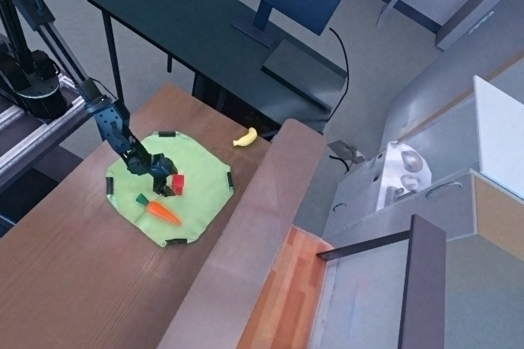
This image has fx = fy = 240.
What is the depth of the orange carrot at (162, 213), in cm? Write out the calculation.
Real size ~ 12.1 cm
Endpoints: (137, 197), (179, 225)
Apparent size = sqrt((179 - 137)**2 + (225 - 197)**2) = 50 px
Depth = focal length * real size / apparent size = 240 * 12.1 / 50 = 58.1 cm
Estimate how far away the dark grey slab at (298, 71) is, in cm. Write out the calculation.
Real size ~ 35.9 cm
Endpoints: (271, 53), (337, 97)
Apparent size = sqrt((337 - 271)**2 + (97 - 53)**2) = 79 px
Depth = focal length * real size / apparent size = 240 * 35.9 / 79 = 109.1 cm
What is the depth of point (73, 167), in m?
1.180
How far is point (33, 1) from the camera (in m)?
0.334
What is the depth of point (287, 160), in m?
0.629
